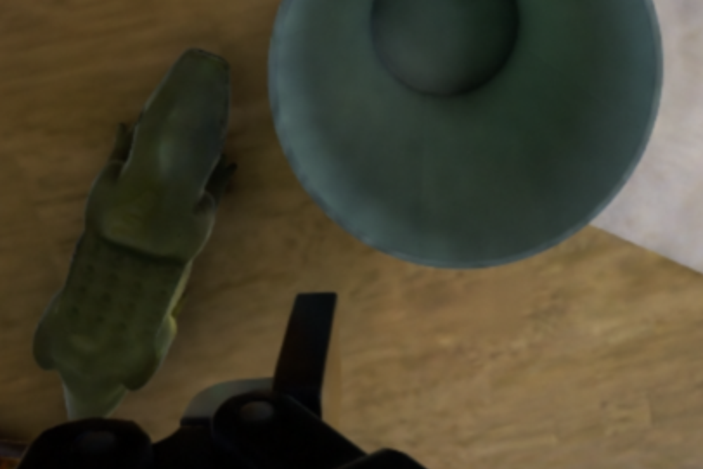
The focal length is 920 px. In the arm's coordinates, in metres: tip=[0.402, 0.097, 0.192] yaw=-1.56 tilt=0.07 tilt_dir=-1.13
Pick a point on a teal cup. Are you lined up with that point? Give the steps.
Teal cup: at (537, 77)
Going straight down, the gripper lands at: (473, 154)
Error right in the picture ≈ 0.022 m
Error up in the picture ≈ 0.020 m
Picture right, in the arm's axes = (cos(yaw), sin(yaw)) = (cos(-1.56), sin(-1.56)) = (0.011, -1.000)
Picture up, in the arm's axes = (-sin(yaw), cos(yaw)) = (1.000, 0.011)
Move = error right * picture right + error up * picture up = 0.022 * (0.011, -1.000) + 0.020 * (1.000, 0.011) = (0.020, -0.022) m
Goal = tip + move = (0.402, 0.097) + (0.020, -0.022) = (0.422, 0.075) m
Length of the move = sqrt(0.020^2 + (-0.022)^2) = 0.030 m
Lined up (within 0.02 m)? 0.030 >= 0.02, so no
